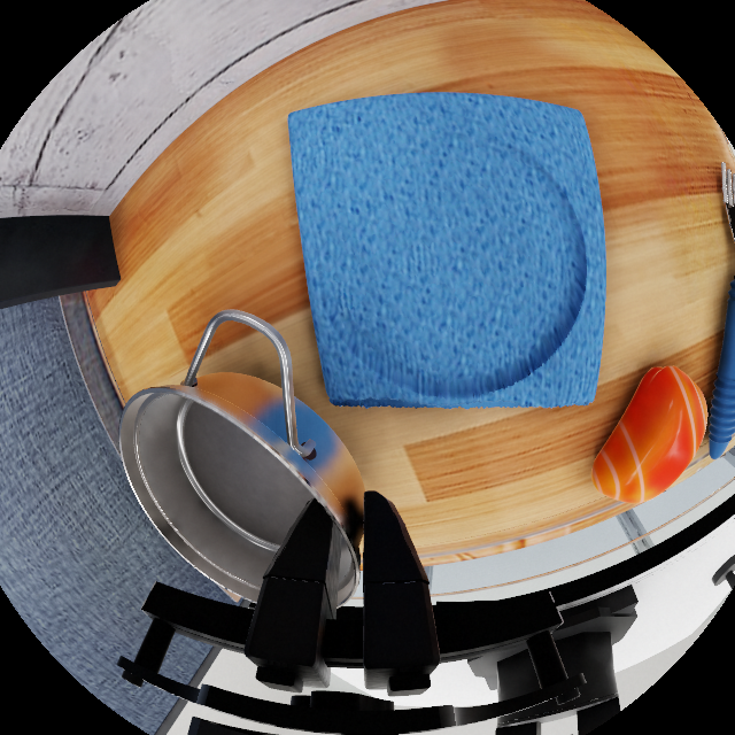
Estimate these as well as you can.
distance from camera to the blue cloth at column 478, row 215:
8.0 centimeters
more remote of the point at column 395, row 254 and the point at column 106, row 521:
the point at column 106, row 521
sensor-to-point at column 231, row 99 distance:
8.6 centimeters
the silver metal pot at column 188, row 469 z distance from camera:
11.7 centimeters
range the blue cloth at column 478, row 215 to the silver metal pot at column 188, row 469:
15.8 centimeters
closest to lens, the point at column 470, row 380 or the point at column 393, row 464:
the point at column 470, row 380
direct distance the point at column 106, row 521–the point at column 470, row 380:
21.9 centimeters
